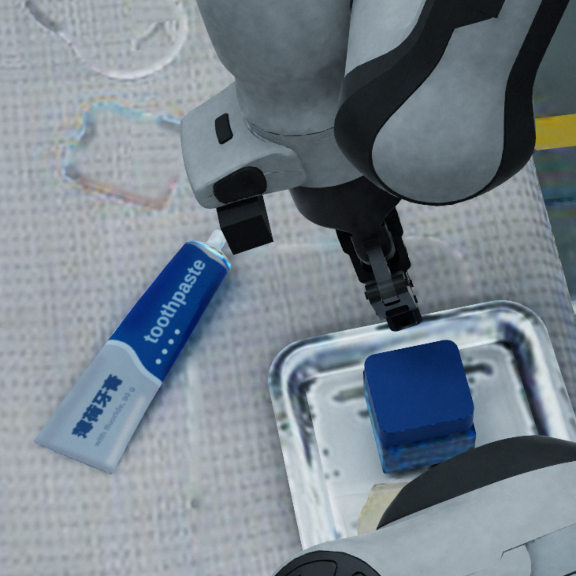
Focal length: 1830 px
I want to know how far the blue box seen at x=413, y=425 is from the camera.
3.8 feet

Can you tell if the spot at pixel x=522, y=158 is more than 5.9 feet away from the camera?
No

How far off is the spot at pixel x=13, y=377 from whoever took this picture?
4.1 feet

Pick the nearer of the spot at pixel x=401, y=539 and the spot at pixel x=233, y=447.
The spot at pixel x=401, y=539

